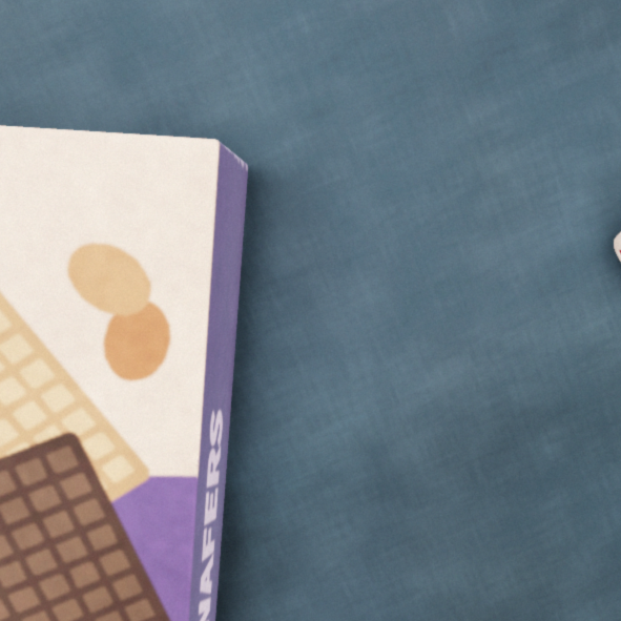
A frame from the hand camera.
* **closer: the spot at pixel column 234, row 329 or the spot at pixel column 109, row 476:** The spot at pixel column 109, row 476.
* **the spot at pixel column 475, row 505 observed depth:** 21.9 cm.
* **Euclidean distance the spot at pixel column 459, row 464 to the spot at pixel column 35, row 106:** 16.8 cm.
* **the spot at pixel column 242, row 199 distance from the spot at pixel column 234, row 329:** 3.9 cm.
